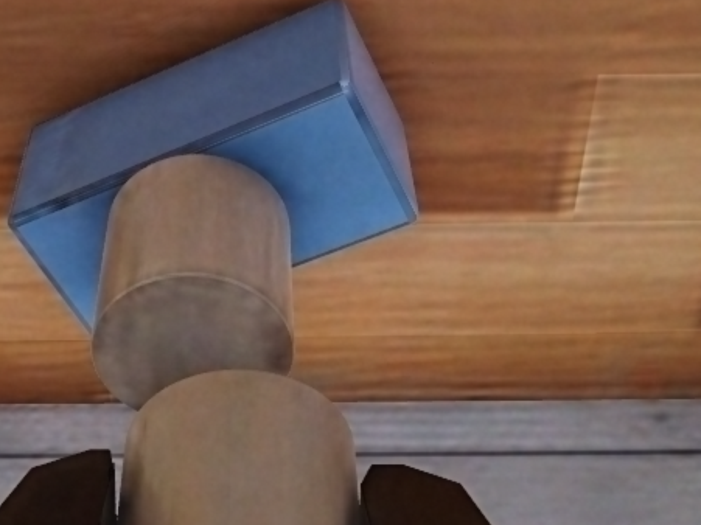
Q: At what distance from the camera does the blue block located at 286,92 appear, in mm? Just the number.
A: 192
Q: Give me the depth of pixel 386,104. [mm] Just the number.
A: 212
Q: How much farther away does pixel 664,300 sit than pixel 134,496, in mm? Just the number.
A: 110
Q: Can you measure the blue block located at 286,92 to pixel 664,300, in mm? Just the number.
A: 101
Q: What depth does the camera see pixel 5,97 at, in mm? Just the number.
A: 217
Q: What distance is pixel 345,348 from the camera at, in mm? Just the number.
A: 258
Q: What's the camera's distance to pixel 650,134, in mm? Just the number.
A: 230
